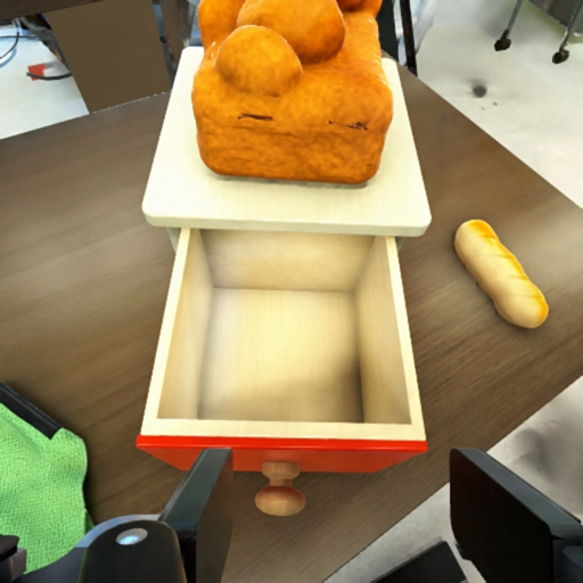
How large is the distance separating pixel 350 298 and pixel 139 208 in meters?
0.198

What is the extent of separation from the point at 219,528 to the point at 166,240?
0.890 feet

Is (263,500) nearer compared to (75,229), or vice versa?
(263,500)

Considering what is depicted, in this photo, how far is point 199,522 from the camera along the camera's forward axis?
0.061m

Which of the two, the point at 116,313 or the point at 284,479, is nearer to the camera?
the point at 284,479

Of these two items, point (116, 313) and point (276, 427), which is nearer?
point (276, 427)

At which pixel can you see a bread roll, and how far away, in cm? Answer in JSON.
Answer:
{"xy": [479, 252], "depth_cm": 30.4}

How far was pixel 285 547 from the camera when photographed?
8.45 inches

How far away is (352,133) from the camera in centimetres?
17.3

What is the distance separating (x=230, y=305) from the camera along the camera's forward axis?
0.272 meters

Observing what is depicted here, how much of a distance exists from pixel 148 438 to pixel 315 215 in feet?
0.412

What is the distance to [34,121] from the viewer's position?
1408mm

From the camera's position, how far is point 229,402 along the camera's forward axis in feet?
0.781

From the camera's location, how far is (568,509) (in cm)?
87.7

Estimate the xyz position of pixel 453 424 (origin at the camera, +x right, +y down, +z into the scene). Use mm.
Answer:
(107, 88, 254)

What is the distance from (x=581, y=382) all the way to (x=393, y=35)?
1017 mm

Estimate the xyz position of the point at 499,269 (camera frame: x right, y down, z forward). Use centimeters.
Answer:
(15.9, -1.7, 29.4)

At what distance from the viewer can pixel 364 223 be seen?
194 millimetres
